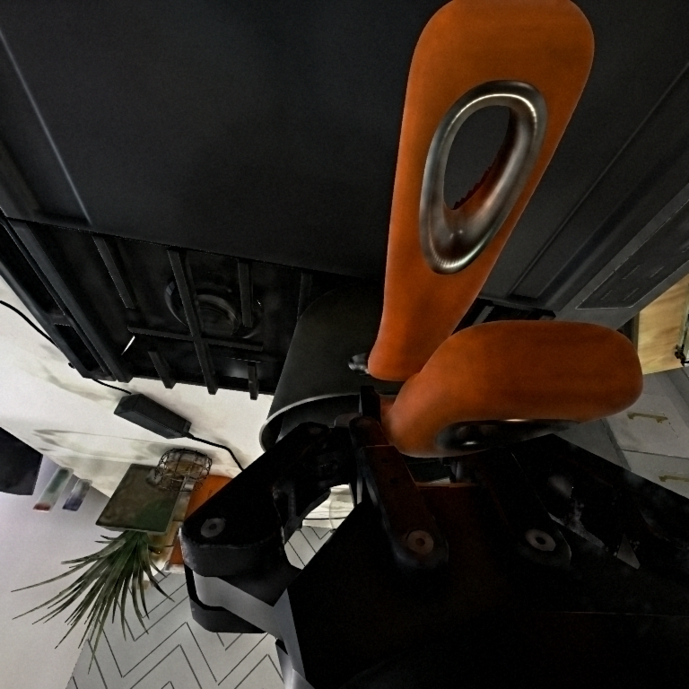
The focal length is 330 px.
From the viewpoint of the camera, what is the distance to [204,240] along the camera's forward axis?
277mm

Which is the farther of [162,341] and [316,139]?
[162,341]

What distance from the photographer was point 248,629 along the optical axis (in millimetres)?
78

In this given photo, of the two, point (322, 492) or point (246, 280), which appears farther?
point (246, 280)

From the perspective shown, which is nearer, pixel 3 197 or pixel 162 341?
pixel 3 197

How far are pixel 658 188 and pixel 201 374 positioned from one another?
0.53 metres

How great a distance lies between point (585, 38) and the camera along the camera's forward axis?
0.155ft

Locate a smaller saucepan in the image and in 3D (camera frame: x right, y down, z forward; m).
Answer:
[530,372], at (0.024, 0.004, 0.043)

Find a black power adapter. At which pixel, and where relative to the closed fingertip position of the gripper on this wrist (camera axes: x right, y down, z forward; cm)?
(153,422), offset (-35.8, 10.4, 39.7)

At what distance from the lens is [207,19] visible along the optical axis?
0.17 m

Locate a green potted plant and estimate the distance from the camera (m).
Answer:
(131, 501), 0.815 m

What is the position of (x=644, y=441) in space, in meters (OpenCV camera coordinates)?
(1.134, 0.368, 1.240)

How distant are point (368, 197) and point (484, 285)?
13.8cm

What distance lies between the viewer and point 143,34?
17.7 cm

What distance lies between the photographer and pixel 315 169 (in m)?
0.23

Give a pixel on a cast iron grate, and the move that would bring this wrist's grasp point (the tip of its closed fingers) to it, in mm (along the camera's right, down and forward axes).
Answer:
(64, 284), offset (-303, -89, 151)

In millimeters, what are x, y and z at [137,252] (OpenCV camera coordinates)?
(-221, -98, 350)

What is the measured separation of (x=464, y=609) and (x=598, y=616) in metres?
0.03

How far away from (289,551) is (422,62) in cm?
159.5

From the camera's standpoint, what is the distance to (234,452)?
759 mm

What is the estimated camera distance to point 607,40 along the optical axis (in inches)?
6.72
